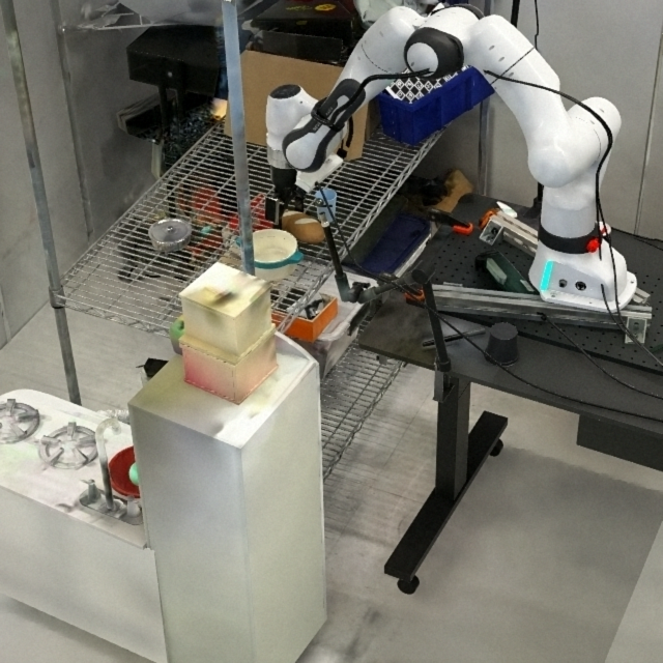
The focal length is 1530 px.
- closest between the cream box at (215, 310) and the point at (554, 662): The cream box at (215, 310).
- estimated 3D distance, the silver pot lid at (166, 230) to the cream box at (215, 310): 75cm.
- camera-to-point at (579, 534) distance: 377cm.
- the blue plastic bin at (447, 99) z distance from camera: 380cm.
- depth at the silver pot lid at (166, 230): 350cm.
